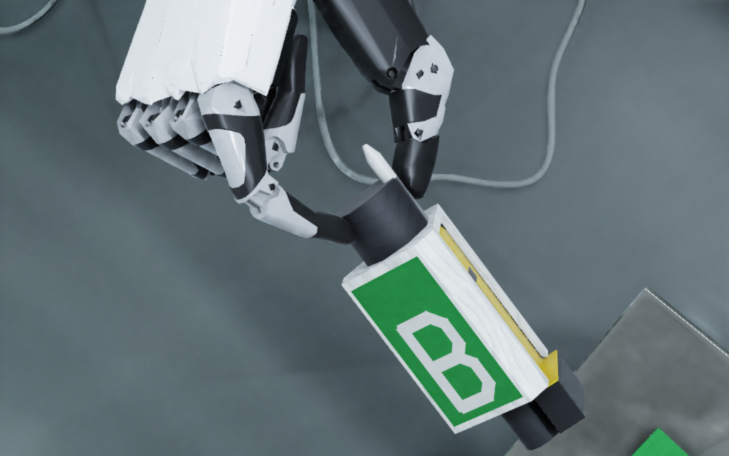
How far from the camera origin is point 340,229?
0.74 metres

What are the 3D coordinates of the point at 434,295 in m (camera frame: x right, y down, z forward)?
(0.026, 0.025, 0.735)

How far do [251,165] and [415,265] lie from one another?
0.07 meters

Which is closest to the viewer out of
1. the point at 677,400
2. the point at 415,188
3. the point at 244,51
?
the point at 244,51

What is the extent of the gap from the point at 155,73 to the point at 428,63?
0.11m

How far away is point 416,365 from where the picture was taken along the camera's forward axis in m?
0.76

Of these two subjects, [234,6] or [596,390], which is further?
[596,390]

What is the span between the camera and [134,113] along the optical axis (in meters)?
0.75

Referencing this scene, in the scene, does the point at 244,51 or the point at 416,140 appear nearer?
the point at 244,51

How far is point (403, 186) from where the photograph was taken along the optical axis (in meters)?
0.75

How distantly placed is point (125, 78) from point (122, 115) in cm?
1.5

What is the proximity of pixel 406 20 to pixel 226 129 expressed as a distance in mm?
94

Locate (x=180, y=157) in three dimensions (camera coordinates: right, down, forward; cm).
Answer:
(-7.1, -2.7, 76.5)

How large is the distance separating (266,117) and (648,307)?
304mm

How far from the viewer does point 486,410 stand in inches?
29.61

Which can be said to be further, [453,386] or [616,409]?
[616,409]

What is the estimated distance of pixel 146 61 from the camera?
29.27 inches

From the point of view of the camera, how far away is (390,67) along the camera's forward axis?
753 millimetres

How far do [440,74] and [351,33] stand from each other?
1.58 inches

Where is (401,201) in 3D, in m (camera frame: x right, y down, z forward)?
(0.014, -0.010, 0.742)

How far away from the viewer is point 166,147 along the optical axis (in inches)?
29.32

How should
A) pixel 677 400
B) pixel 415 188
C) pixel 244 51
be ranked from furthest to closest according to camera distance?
pixel 677 400 > pixel 415 188 > pixel 244 51

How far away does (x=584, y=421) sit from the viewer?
0.98 m
